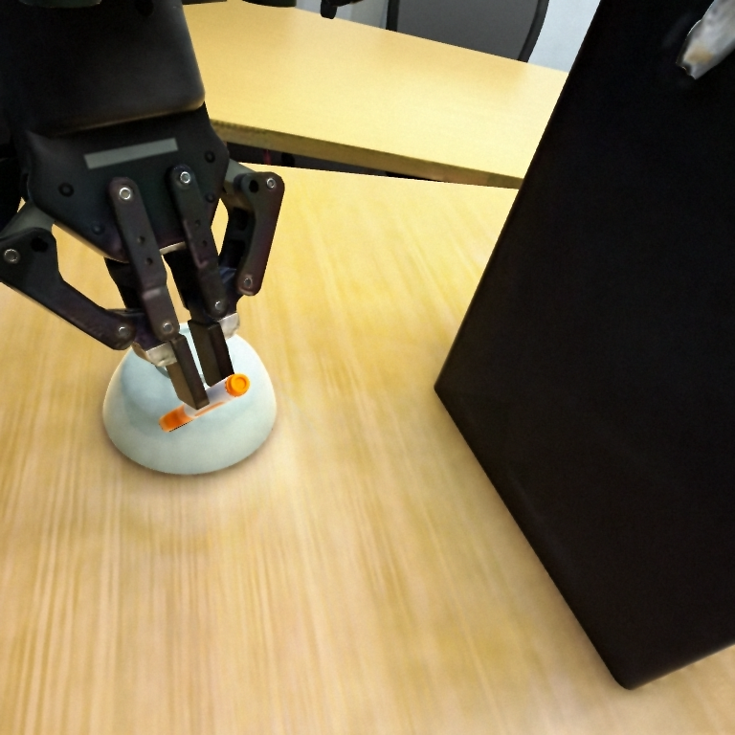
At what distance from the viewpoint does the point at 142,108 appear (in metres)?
0.190

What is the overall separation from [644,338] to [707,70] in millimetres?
132

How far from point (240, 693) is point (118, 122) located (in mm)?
295

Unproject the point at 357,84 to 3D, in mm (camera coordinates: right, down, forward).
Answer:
(-19, -545, 1052)

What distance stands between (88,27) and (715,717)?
19.71 inches

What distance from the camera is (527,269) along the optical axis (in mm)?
380

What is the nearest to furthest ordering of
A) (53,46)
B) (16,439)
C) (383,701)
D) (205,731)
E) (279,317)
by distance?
(53,46)
(205,731)
(383,701)
(16,439)
(279,317)

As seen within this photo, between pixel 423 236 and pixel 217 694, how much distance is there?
21.99 inches

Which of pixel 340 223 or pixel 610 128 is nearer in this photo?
pixel 610 128

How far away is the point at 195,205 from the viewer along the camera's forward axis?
230 millimetres

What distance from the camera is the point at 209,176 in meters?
0.238

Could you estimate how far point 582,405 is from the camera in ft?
1.156

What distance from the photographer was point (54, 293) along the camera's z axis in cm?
20.4

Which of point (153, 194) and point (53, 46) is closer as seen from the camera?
point (53, 46)

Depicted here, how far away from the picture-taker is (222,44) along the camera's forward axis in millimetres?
1047

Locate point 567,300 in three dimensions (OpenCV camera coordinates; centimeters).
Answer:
(12.9, -4.3, 35.1)

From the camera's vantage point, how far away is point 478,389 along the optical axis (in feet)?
1.476
